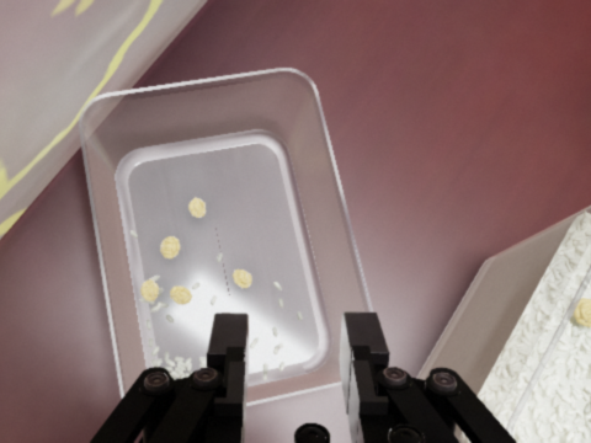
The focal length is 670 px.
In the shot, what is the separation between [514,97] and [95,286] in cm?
24.3

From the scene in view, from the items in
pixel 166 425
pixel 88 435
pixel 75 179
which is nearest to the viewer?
pixel 166 425

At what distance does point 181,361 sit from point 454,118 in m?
0.19

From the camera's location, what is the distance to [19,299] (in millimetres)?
308

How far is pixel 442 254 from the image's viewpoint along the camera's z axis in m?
0.34

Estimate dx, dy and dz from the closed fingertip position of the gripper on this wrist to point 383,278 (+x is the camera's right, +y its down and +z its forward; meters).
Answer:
(0.044, 0.000, 0.167)

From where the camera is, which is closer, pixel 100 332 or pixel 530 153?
pixel 100 332

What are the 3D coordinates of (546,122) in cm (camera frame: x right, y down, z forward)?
(13.7, -5.4, 37.2)

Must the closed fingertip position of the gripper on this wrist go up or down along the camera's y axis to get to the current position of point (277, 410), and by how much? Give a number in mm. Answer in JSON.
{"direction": "down", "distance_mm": 59}

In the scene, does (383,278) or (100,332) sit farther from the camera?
(383,278)

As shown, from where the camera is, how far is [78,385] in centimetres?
30.2

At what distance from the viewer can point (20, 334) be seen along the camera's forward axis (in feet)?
1.00

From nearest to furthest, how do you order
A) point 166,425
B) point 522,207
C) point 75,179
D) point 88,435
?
1. point 166,425
2. point 88,435
3. point 75,179
4. point 522,207

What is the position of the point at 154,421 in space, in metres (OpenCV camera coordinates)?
(-0.028, 0.040, 0.134)

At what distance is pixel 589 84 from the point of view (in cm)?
38.2

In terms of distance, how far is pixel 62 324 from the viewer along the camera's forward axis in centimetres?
30.8

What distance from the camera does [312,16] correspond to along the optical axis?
369 mm

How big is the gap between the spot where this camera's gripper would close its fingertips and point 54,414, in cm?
17.8

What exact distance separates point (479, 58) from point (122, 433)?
315mm

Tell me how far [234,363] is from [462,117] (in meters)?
0.26

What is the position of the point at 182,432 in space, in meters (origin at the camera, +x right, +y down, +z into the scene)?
(-0.021, 0.039, 0.123)

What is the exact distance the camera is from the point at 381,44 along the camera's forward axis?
1.215 feet

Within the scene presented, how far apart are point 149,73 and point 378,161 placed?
0.419 feet

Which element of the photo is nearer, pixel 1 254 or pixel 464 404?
pixel 464 404

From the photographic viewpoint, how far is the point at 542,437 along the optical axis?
240mm

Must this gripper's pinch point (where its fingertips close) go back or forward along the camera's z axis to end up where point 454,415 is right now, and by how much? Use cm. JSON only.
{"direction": "back", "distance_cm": 3.7}

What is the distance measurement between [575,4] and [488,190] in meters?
0.13
